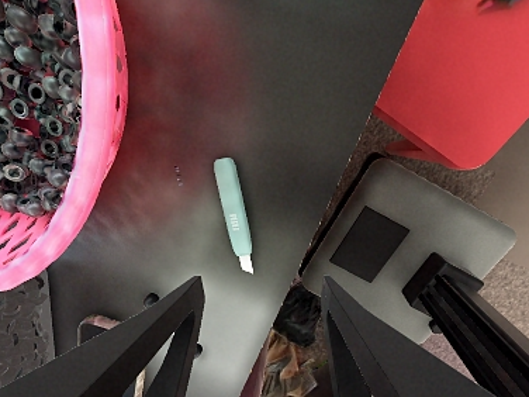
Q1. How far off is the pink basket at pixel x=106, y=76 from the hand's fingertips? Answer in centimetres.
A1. 11.5

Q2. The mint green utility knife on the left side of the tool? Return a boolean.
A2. true

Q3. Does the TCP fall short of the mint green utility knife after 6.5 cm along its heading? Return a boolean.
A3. true

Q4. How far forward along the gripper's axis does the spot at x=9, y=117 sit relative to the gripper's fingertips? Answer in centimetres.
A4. 13.8

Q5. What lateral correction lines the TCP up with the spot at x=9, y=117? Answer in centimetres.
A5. left by 20.3

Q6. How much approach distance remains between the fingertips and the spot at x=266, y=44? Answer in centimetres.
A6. 14.8

